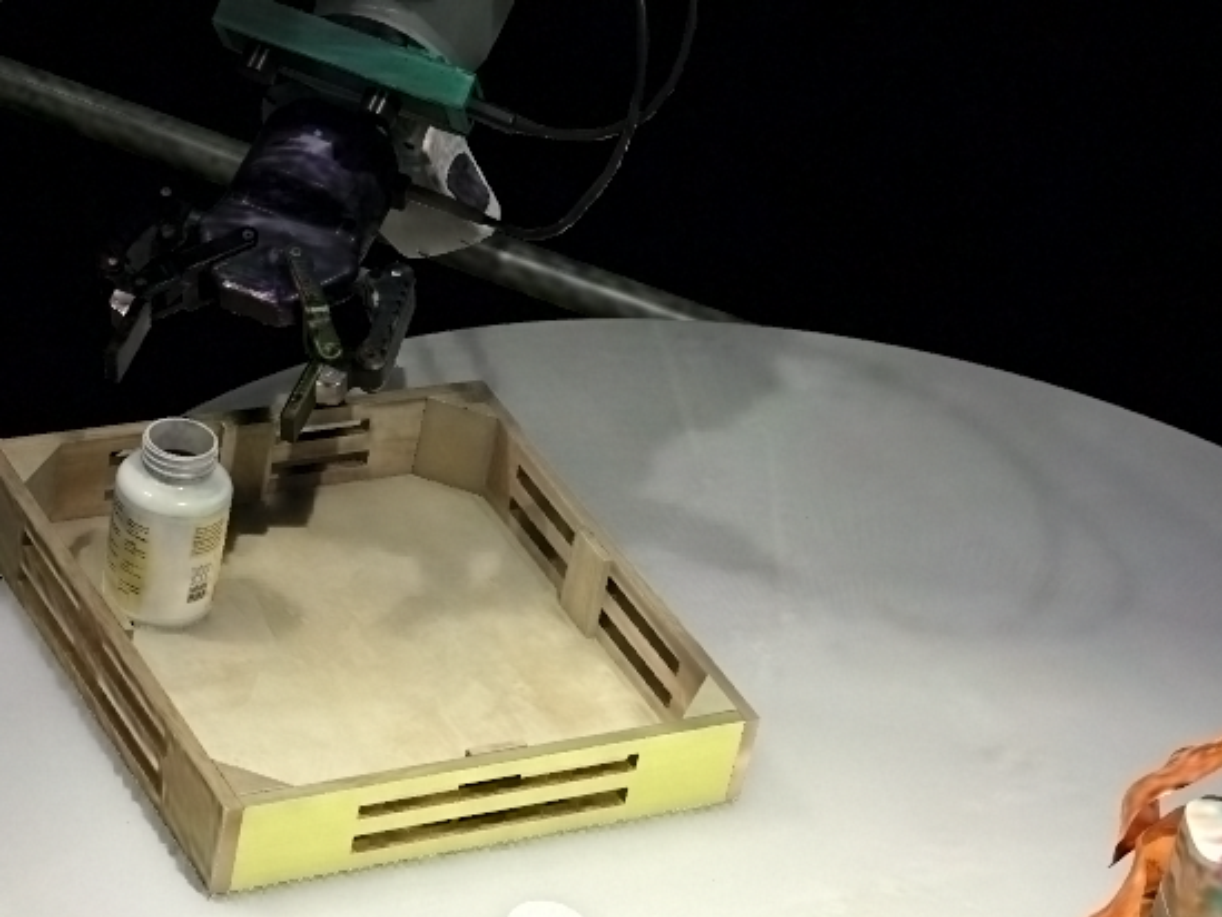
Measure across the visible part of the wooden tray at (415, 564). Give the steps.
Real size ~ 29.0 cm
Edges: (65, 676), (638, 570)
Size in the image = sqrt((638 - 65)**2 + (676 - 570)**2) = 583 px
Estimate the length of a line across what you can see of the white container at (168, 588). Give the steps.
Real size ~ 10.3 cm
Edges: (153, 627), (183, 418)
Size in the image = sqrt((183 - 153)**2 + (627 - 418)**2) = 211 px
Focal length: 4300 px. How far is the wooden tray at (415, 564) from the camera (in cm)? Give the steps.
Distance from the camera = focal length * real size / size in the image = 4300 * 29.0 / 583 = 213.9 cm
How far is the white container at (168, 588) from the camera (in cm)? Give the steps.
Distance from the camera = focal length * real size / size in the image = 4300 * 10.3 / 211 = 209.9 cm
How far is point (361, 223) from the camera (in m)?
2.107
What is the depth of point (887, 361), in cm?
245.0
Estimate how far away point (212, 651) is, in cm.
209.3
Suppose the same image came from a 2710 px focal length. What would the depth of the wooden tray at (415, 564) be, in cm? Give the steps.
Distance from the camera = focal length * real size / size in the image = 2710 * 29.0 / 583 = 134.8 cm
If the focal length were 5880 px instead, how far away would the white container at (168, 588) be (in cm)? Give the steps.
Distance from the camera = focal length * real size / size in the image = 5880 * 10.3 / 211 = 287.0 cm
